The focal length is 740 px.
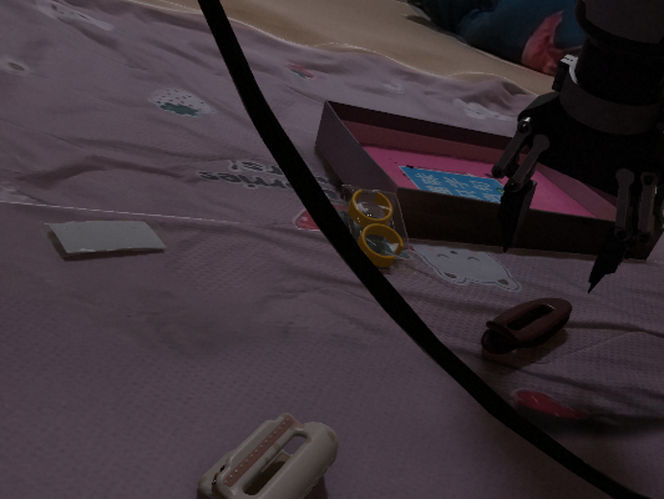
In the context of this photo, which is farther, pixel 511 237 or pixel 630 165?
pixel 511 237

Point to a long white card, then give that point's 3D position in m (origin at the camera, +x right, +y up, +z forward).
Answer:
[148, 236], at (-0.132, 0.009, 0.527)

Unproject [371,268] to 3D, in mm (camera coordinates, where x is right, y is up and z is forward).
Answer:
(9, -4, 172)

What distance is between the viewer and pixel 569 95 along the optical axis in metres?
0.418

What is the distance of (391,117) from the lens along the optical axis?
873 mm

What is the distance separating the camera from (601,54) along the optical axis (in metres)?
0.392

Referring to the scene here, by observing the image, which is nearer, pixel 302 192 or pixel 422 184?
pixel 302 192

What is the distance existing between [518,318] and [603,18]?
260 mm

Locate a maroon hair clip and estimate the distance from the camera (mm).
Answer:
(508, 322), 535 mm

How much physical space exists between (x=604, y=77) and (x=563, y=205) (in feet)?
1.593

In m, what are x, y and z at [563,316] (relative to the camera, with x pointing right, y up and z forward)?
(0.175, -0.050, 0.559)

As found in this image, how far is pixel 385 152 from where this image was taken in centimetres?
86.2

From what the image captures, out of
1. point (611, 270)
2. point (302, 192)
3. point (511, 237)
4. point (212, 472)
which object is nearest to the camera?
point (302, 192)

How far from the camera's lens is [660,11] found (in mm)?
353

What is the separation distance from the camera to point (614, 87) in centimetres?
39.6

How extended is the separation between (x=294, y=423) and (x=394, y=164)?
1.696ft

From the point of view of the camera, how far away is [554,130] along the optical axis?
445 mm

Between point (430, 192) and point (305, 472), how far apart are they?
14.52 inches

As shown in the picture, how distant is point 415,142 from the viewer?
898 mm
